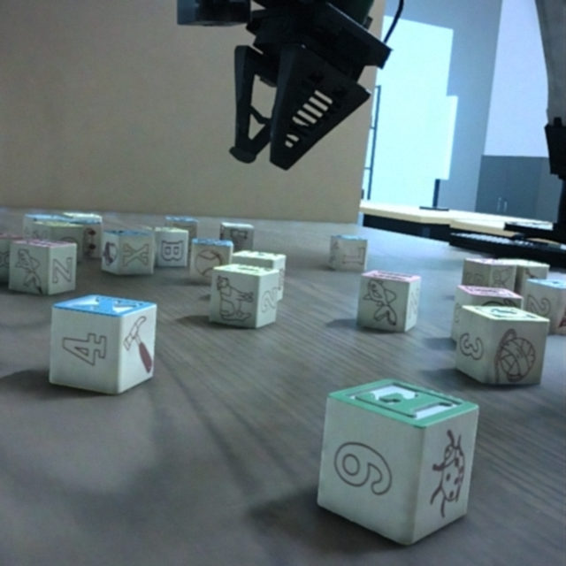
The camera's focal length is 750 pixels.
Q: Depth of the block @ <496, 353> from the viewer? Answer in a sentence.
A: In camera coordinates, the block @ <496, 353> has a depth of 33.1 cm.
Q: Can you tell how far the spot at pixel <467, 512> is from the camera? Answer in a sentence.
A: The image puts the spot at pixel <467, 512> at a depth of 20.1 cm.
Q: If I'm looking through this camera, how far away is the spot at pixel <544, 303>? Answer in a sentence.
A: The distance between the lens and the spot at pixel <544, 303> is 46.9 cm.
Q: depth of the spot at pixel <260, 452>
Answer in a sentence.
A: Seen from the camera, the spot at pixel <260, 452> lies at a depth of 23.2 cm.
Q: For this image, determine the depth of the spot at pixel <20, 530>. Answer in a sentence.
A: Relative to the camera, the spot at pixel <20, 530> sits at a depth of 17.2 cm.
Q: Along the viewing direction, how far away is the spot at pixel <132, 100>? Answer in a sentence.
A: From the lens, the spot at pixel <132, 100> is about 116.2 cm away.
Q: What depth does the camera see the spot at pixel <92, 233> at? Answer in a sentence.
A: The image puts the spot at pixel <92, 233> at a depth of 63.7 cm.
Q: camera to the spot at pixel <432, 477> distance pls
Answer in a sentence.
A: The spot at pixel <432, 477> sits 18.2 cm from the camera.
